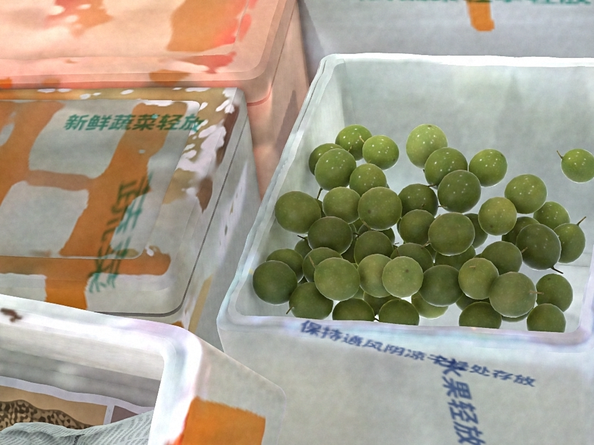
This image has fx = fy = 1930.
distance between the round green fruit @ (473, 287) and pixel (471, 211): 0.56 meters
dist pixel (154, 303) to pixel (75, 302): 0.10 meters
farther object (pixel (75, 302) | pixel (471, 211)): pixel (471, 211)
depth reading for the round green fruit @ (473, 287): 2.35 meters
pixel (495, 245) camera depth: 2.41 meters
sensor-to-pixel (193, 73) distance: 2.65 meters
pixel (538, 263) camera range: 2.45 meters
